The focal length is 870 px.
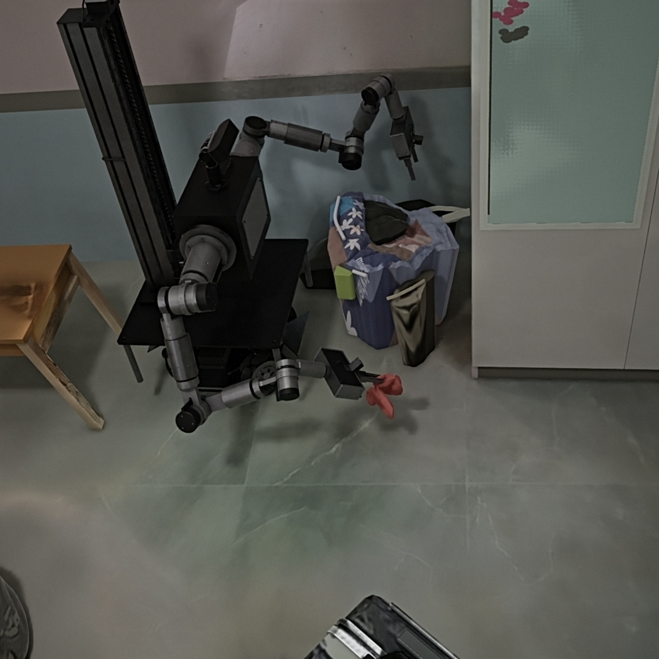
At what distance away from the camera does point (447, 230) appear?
2.80m

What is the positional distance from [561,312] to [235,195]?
977 mm

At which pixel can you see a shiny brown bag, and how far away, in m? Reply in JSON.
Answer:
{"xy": [419, 316], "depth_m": 2.695}

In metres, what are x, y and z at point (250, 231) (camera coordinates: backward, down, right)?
(-2.439, -0.274, -0.220)

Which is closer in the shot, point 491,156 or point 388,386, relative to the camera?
point 491,156

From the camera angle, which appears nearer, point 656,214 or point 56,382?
point 656,214

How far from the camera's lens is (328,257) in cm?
302.1

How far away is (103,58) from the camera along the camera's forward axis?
2.12 m

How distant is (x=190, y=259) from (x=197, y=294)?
14.6 cm

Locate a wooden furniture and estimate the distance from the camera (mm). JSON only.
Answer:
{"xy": [41, 292], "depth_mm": 2587}

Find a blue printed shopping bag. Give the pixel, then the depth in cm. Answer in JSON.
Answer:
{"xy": [356, 272], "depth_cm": 263.1}

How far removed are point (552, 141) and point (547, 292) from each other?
49.2 cm

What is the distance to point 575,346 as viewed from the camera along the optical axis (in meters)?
2.56

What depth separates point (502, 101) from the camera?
203.3cm

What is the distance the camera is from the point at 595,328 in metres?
2.50

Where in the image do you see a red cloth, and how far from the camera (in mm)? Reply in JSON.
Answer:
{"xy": [377, 389], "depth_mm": 2458}

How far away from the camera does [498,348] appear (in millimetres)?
2610

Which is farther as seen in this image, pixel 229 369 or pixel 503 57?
pixel 229 369

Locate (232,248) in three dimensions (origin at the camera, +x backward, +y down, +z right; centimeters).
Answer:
(-233.7, -21.8, -26.0)

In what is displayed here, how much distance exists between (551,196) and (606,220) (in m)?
0.16

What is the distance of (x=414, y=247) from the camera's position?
2.69 m
